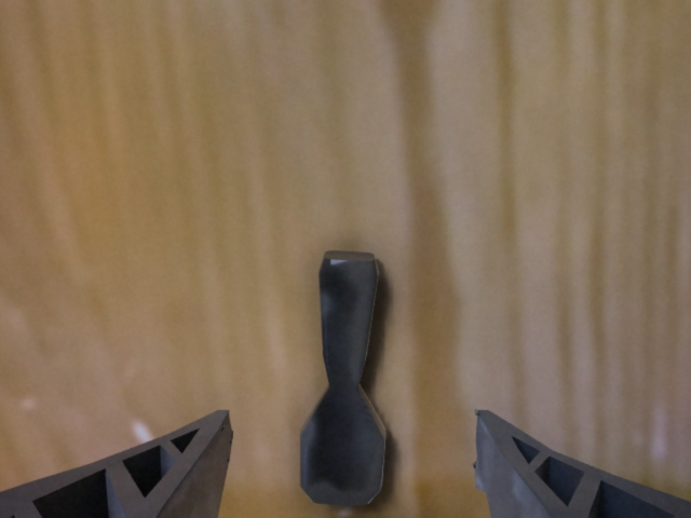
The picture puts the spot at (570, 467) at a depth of 0.097 m.
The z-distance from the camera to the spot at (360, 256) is 0.144 m.
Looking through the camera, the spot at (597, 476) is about 0.093 m away.
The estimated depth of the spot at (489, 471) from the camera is 0.109 m.
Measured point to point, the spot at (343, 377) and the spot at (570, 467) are 0.055 m apart.
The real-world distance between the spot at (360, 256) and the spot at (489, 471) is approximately 0.046 m.
